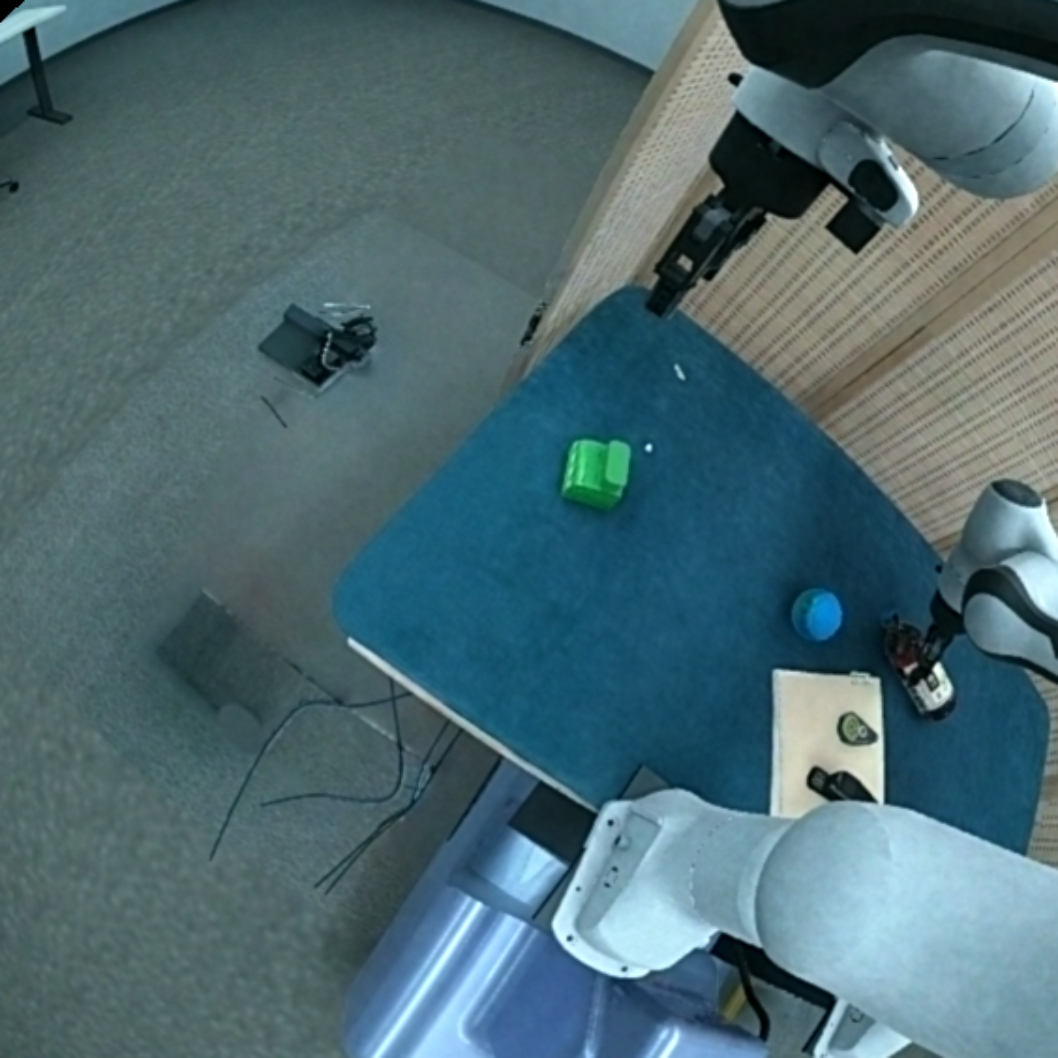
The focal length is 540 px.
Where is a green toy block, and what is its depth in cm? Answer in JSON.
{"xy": [593, 468], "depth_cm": 60.0}
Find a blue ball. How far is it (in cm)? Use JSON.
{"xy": [809, 623], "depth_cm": 62.6}
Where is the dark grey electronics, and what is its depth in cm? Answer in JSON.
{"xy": [284, 344], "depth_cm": 131.0}
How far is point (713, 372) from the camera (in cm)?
76.1
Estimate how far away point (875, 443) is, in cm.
102.2
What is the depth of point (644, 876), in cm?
44.0
